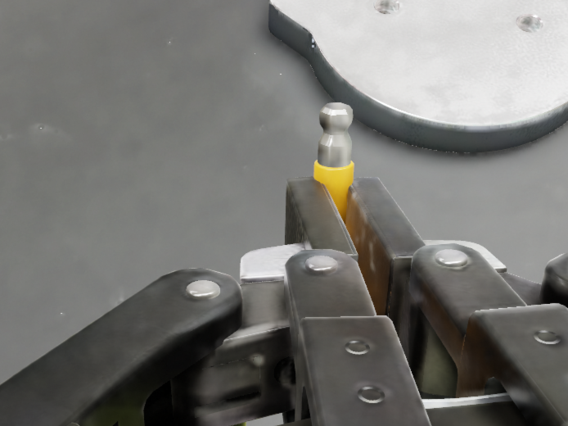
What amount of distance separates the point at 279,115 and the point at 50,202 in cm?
12.0

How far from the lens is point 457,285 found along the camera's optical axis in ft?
0.394

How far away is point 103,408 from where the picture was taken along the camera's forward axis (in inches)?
3.68

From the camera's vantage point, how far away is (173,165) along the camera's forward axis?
394 mm

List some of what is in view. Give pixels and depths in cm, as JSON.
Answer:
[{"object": "silver metal plate", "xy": [512, 33], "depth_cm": 42.0}, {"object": "orange hex key", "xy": [334, 148], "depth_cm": 15.8}]

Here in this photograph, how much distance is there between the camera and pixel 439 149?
40.3cm

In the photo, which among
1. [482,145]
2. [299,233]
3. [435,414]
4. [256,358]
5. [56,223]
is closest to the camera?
[435,414]

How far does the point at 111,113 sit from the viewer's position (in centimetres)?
41.1

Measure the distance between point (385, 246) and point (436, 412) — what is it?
4.5cm

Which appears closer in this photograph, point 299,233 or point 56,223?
point 299,233

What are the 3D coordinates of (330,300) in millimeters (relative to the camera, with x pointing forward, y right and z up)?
(115, 6, -12)

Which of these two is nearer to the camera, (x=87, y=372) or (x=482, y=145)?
(x=87, y=372)

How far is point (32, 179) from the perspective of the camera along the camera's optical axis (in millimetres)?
387

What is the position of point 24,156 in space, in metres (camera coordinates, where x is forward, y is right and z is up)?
(0.395, -0.126, 0.027)

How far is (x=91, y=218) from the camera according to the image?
376 mm

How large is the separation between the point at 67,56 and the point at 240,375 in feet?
1.144

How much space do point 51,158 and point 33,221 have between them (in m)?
0.037

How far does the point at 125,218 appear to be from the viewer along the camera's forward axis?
37.7 centimetres
